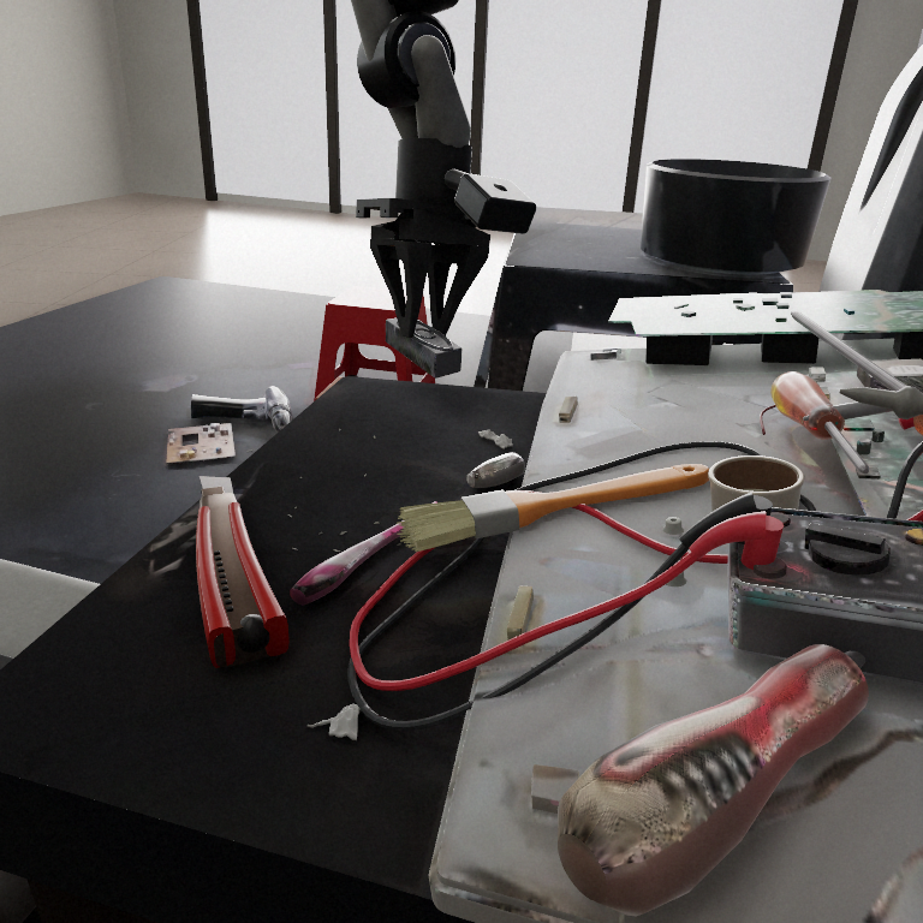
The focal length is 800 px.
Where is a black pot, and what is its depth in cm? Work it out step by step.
Position in the image: (704, 228)
Opposite edges: (643, 210), (817, 223)
Apparent size = √((817 − 643)² + (223 − 210)²) = 174 px
Actual size ≈ 29.6 cm
Depth = focal length × actual size ÷ apparent size = 800 × 29.6 ÷ 174 = 136.1 cm
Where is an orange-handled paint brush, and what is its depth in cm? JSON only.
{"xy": [442, 530], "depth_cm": 40.8}
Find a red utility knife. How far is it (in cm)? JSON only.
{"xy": [225, 569], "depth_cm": 39.2}
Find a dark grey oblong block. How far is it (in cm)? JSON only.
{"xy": [423, 345], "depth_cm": 61.7}
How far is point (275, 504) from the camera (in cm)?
49.5
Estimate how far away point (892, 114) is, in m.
0.988
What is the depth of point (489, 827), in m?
0.250
